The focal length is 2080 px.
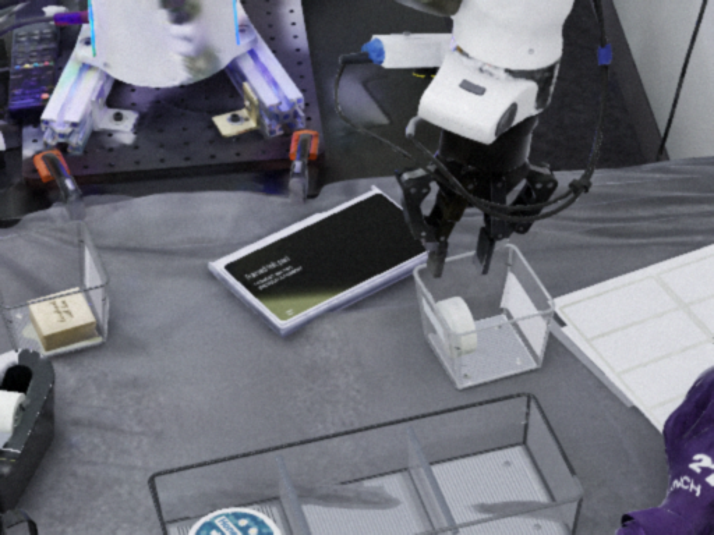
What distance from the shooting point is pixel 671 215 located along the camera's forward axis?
6.653 feet

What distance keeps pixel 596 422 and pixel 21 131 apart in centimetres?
70.9

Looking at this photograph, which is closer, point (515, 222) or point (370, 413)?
point (515, 222)

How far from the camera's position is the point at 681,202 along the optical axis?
2.035 metres

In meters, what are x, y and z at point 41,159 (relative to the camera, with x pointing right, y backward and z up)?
(-0.316, -2.080, 0.108)

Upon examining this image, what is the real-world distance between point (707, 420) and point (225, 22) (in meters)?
0.689

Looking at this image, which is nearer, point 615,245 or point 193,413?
point 193,413

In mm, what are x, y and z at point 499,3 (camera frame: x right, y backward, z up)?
(109, -1579, 201)

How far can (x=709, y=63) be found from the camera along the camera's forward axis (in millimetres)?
2847

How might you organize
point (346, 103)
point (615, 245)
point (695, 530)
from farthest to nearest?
point (346, 103), point (615, 245), point (695, 530)

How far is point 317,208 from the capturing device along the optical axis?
6.651 ft

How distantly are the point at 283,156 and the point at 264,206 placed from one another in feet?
0.277

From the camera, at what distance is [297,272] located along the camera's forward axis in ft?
6.379

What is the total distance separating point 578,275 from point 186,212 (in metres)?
0.384

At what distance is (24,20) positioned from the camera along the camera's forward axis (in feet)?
7.105

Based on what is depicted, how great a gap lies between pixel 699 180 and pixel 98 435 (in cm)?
65.6

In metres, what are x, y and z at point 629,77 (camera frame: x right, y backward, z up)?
(0.441, -3.355, 0.308)

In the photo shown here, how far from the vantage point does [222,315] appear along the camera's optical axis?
6.319 feet

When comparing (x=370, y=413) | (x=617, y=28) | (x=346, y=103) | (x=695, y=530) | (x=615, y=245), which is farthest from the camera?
(x=617, y=28)

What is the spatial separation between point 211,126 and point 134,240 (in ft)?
0.612

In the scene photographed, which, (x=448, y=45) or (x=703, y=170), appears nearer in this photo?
(x=448, y=45)

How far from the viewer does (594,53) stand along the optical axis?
3513 millimetres

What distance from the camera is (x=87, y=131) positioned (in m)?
2.105
